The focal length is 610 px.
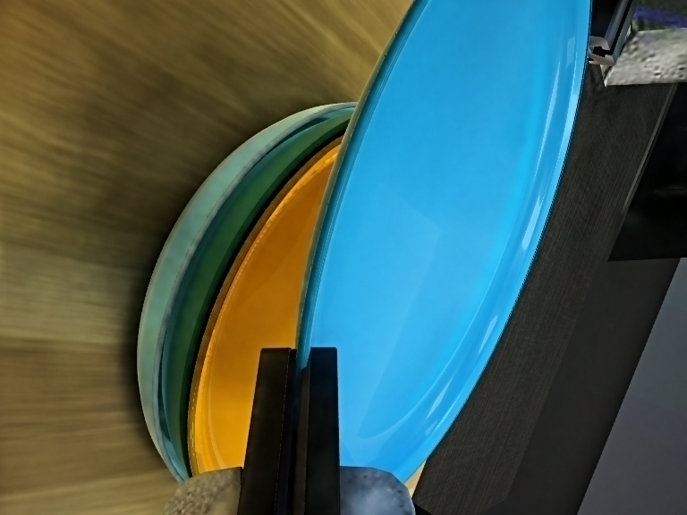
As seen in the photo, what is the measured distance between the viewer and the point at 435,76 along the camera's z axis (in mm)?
138

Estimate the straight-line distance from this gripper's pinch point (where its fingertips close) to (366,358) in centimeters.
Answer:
3.9

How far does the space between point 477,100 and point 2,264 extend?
5.50 inches

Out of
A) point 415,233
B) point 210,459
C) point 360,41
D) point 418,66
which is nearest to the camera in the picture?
point 418,66

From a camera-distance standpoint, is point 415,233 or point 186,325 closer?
point 415,233

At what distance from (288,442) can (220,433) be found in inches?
5.15

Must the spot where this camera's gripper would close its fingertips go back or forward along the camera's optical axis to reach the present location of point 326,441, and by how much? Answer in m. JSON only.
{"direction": "back", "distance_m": 0.025}

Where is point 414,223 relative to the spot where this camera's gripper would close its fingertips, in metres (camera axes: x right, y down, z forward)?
(0.027, -0.034, 0.033)

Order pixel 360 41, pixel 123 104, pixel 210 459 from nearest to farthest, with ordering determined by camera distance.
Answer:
1. pixel 123 104
2. pixel 210 459
3. pixel 360 41

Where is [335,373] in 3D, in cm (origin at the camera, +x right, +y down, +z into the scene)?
(-0.2, 2.1, 11.1)

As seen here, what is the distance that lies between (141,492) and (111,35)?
0.175 m

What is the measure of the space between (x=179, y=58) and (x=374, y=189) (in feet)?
0.324

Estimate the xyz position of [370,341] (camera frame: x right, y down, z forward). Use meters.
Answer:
(0.007, 0.022, 0.158)

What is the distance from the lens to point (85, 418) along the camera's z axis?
211 millimetres

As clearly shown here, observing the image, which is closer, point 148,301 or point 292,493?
point 292,493

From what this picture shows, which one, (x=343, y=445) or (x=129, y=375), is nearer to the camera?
(x=343, y=445)

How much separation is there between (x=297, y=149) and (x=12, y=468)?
0.138 m

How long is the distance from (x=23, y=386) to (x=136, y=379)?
0.042m

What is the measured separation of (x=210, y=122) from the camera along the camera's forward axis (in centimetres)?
21.2

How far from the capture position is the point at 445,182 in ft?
0.543

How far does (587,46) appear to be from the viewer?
21.5 cm

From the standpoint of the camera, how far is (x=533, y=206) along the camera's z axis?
24.9cm

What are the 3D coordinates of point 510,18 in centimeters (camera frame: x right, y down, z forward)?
(4.6, -6.6, 16.6)

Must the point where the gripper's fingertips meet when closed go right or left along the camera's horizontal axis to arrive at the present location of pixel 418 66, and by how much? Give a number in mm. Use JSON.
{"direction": "right", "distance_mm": 24}

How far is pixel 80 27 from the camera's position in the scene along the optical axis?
0.166 m

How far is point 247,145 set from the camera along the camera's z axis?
0.213 m

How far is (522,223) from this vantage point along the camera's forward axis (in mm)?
250
